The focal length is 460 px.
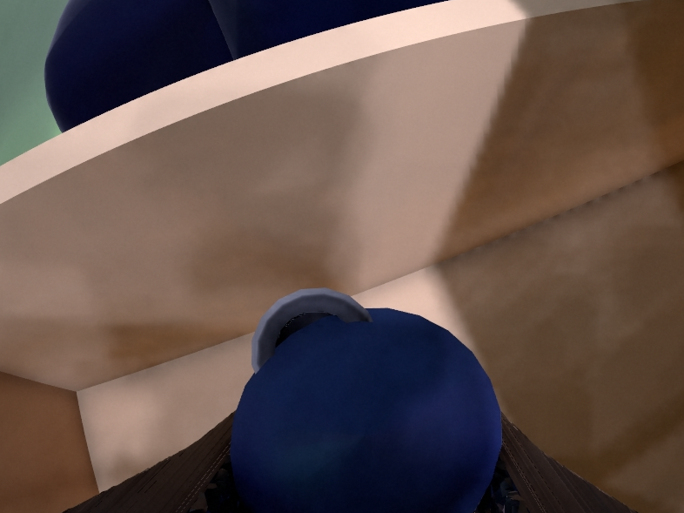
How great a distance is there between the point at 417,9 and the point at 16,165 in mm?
86

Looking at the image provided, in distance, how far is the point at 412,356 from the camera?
0.062 meters

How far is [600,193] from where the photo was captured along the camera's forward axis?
19.4 cm

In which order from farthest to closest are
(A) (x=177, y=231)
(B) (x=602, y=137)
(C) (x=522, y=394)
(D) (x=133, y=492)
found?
(C) (x=522, y=394) > (B) (x=602, y=137) > (A) (x=177, y=231) > (D) (x=133, y=492)

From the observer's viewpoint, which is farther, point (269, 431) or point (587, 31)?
point (587, 31)

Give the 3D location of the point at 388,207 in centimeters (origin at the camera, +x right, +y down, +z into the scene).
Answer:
(1.3, -1.4, 13.1)

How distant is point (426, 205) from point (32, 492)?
6.77 inches

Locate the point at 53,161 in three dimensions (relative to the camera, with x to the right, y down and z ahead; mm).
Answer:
(-55, -17, 74)

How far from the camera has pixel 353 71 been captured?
3.08 inches

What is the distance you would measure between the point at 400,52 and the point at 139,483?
80 millimetres

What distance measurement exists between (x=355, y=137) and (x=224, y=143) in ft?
0.093

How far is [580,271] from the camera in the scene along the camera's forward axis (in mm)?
185

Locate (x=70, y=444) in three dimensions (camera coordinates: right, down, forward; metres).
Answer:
(-0.116, 0.081, 0.164)

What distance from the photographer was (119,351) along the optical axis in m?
0.159

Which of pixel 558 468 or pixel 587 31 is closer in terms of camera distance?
pixel 558 468

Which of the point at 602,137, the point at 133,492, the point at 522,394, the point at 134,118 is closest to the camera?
the point at 133,492

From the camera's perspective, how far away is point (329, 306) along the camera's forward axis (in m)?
0.068

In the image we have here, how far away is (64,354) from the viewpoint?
0.475ft

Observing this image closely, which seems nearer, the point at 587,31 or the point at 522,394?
the point at 587,31

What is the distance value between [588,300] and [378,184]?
0.121 metres

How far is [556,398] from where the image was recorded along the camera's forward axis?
16.7 cm

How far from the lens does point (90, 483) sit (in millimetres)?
164

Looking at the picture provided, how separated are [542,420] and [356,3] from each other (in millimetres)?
186
